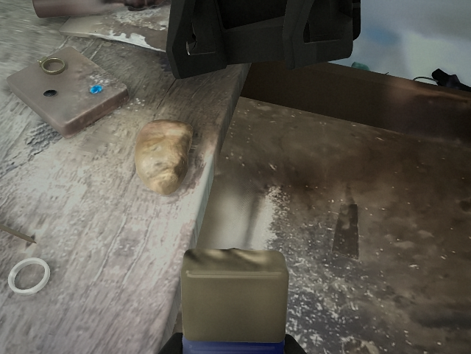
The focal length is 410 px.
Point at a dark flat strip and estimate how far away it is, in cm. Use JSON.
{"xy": [348, 214], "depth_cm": 38.9}
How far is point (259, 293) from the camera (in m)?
0.087
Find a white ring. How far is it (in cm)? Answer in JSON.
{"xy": [12, 273], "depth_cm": 22.8}
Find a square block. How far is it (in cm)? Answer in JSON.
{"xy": [57, 108], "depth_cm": 29.9}
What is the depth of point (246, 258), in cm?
9.0
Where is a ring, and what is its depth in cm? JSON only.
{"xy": [43, 61], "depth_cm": 32.4}
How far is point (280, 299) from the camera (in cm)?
8.8
